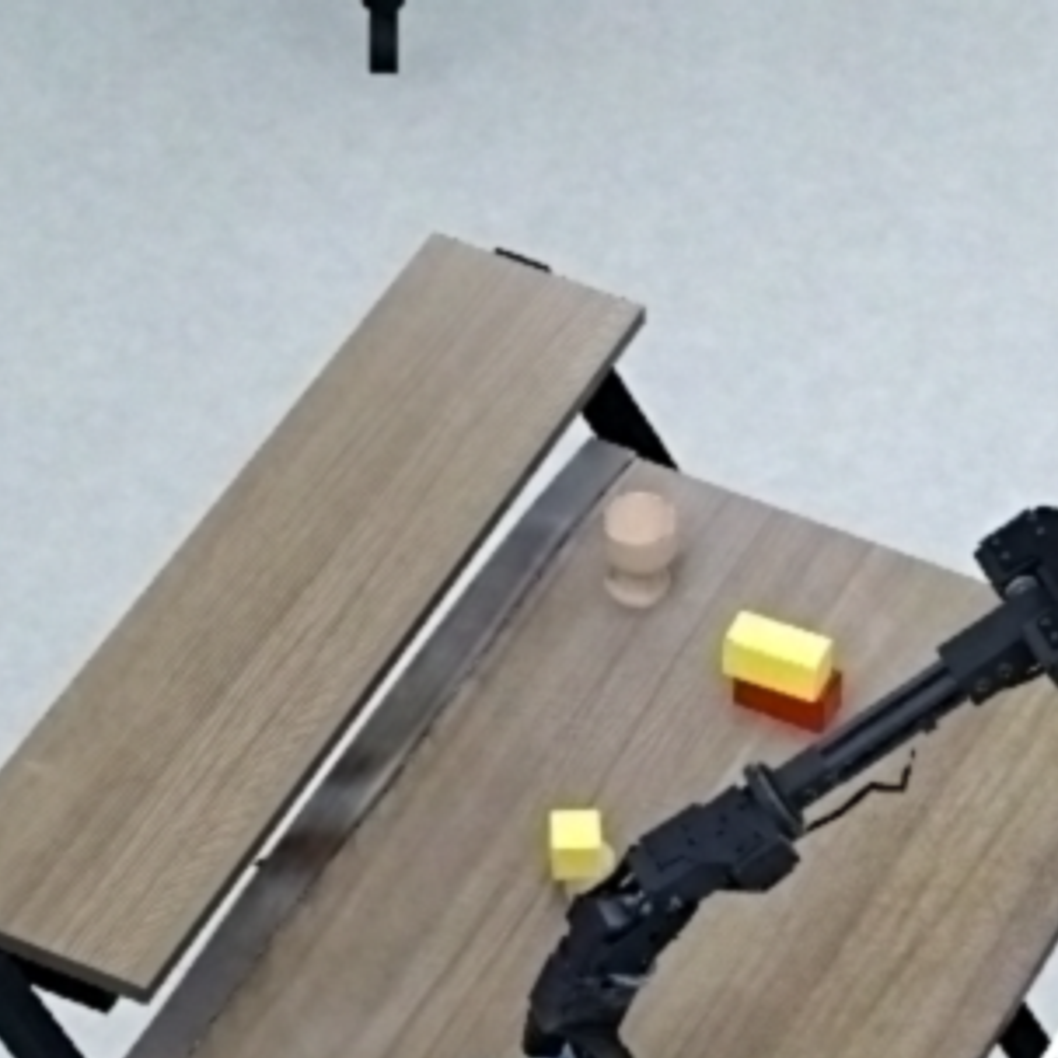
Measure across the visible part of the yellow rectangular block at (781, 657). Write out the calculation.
Actual span ≈ 6.7 cm
Edges: (725, 639), (830, 674)
Apparent span = √((830 - 725)² + (674 - 639)²) = 111 px
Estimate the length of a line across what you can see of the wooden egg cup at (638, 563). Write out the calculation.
Actual span ≈ 7.1 cm
Edges: (638, 493), (638, 606)
Apparent span = 606 - 493 = 113 px
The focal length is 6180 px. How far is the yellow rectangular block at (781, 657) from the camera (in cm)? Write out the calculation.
Depth = focal length · actual span / apparent span = 6180 · 6.7 / 111 = 373.0 cm
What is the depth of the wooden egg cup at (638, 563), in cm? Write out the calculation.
Depth = focal length · actual span / apparent span = 6180 · 7.1 / 113 = 388.3 cm
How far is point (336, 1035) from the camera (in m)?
3.587
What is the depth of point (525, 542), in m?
3.870
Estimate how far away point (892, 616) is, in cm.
385.1
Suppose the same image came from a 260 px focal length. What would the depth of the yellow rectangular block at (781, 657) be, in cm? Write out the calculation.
Depth = focal length · actual span / apparent span = 260 · 6.7 / 111 = 15.7 cm
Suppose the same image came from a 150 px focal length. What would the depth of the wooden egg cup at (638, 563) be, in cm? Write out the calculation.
Depth = focal length · actual span / apparent span = 150 · 7.1 / 113 = 9.4 cm
